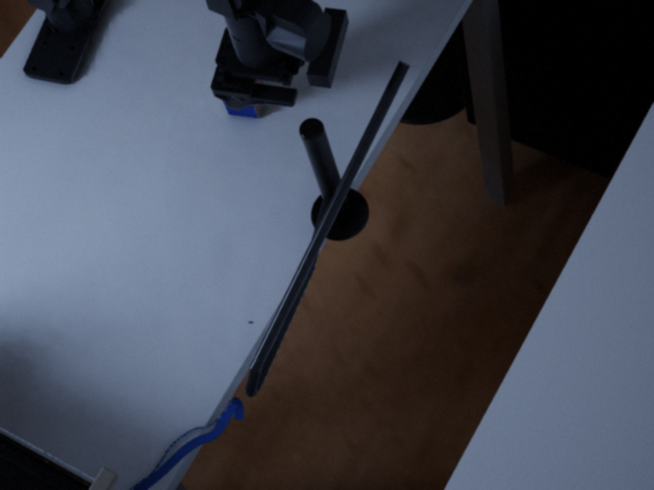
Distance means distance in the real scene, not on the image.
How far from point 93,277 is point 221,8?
387 millimetres

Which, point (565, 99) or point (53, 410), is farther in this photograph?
point (565, 99)

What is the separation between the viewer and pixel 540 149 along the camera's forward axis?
2.50 m

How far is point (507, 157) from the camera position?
2.35m

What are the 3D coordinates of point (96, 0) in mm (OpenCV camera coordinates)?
(-305, -324, 1889)

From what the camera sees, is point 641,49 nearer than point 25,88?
No

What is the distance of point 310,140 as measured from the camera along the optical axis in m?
1.52

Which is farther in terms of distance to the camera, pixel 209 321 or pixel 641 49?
pixel 641 49

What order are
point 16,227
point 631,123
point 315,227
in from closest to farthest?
point 315,227 < point 16,227 < point 631,123

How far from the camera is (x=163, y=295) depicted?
1.69m

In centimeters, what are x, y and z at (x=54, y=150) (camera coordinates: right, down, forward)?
(-34.6, -12.0, 181.0)

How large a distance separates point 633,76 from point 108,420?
43.78 inches

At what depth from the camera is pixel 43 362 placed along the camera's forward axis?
168.1 cm

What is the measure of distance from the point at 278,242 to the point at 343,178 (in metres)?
0.24

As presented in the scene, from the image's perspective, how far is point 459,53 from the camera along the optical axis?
7.740 ft

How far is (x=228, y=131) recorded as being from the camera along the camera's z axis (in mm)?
1780

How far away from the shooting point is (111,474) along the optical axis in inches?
56.78

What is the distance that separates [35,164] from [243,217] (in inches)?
11.37

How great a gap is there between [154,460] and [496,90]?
0.85 m

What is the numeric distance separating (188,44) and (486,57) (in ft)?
1.51

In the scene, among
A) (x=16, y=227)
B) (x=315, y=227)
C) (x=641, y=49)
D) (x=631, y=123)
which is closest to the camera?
(x=315, y=227)

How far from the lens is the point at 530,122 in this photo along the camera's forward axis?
243.8cm

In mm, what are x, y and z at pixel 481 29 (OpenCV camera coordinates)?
(216, -302, 2001)
